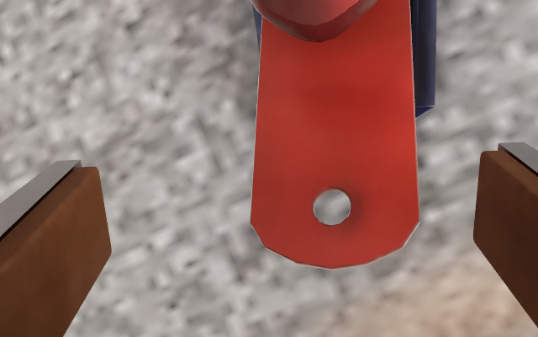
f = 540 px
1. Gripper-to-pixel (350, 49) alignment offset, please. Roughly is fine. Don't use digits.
one centimetre to the right and two centimetres up
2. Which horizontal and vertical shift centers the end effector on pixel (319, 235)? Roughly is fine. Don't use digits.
one centimetre to the right and one centimetre down
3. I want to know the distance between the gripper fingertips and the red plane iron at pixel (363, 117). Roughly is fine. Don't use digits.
three centimetres
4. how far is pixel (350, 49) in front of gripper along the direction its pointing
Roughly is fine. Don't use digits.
three centimetres
